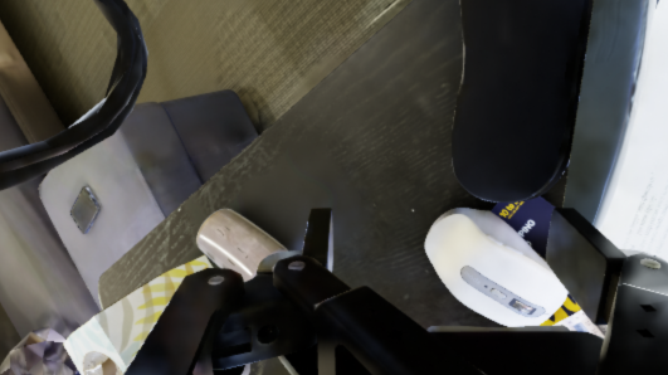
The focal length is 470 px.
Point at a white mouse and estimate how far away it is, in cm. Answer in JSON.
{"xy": [473, 247], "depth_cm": 30.7}
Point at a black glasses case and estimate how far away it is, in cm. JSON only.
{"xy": [532, 71], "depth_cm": 24.2}
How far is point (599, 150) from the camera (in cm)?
19.5
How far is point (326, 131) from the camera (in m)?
0.384
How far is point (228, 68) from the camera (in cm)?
144.2
